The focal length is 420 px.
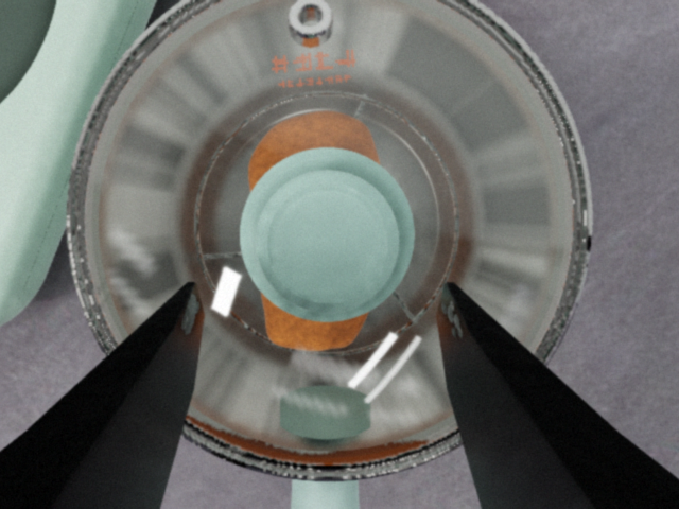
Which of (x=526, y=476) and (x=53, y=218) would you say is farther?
(x=53, y=218)

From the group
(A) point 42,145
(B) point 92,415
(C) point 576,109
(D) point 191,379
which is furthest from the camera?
(C) point 576,109

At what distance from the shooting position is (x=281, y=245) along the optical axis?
8.8 centimetres

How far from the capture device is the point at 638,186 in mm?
234

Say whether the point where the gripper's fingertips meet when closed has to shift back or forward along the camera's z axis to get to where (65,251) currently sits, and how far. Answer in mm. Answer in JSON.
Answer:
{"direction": "forward", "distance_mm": 136}

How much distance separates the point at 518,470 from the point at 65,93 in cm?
19.7

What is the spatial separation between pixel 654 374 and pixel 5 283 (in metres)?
0.33

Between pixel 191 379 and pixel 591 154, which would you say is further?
pixel 591 154

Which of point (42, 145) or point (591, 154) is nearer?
point (42, 145)

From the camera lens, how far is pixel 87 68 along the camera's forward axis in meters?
0.17

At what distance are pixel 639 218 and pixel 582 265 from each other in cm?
13.7

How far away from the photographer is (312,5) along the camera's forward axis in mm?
119

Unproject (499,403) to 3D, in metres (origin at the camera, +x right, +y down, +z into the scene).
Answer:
(0.024, 0.023, 0.066)

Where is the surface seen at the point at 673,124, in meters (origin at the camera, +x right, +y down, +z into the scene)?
(0.175, -0.068, 0.231)

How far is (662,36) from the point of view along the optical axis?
0.23 meters

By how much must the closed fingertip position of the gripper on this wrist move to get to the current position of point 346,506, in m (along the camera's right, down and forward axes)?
(0.007, 0.089, 0.077)

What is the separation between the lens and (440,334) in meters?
0.09

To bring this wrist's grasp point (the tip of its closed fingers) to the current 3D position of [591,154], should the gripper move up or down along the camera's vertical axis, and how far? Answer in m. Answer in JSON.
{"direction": "up", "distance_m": 0.064}

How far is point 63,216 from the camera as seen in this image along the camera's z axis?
0.19 meters

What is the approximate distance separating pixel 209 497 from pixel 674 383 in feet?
0.89

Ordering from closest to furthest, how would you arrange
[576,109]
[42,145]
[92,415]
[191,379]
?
1. [92,415]
2. [191,379]
3. [42,145]
4. [576,109]

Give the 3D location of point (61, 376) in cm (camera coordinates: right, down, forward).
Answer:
(-16.0, 7.0, 23.3)

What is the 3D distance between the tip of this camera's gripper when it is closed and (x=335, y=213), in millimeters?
20

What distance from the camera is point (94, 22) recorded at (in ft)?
0.54

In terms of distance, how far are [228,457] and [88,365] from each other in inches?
5.75

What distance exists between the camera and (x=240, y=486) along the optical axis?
243mm

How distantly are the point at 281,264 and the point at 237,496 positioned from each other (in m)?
0.21
